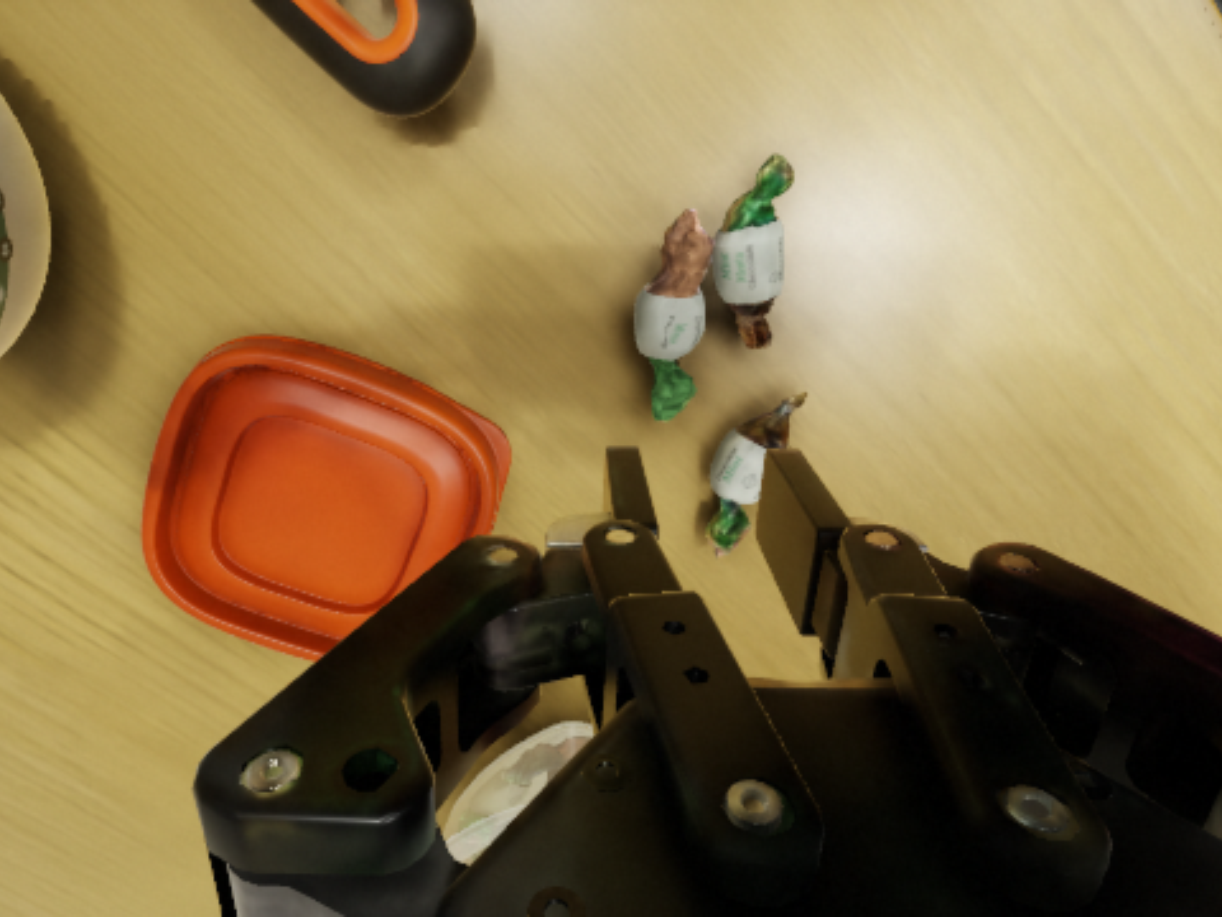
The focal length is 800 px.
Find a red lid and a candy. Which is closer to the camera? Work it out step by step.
Red lid: at (347, 518), depth ≈ 27.4 cm
Candy: at (663, 317), depth ≈ 23.6 cm
Comparison: 23.6 < 27.4
Closer to the camera: candy
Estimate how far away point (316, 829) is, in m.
0.08
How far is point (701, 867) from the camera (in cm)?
7.1
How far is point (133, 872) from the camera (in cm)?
35.1
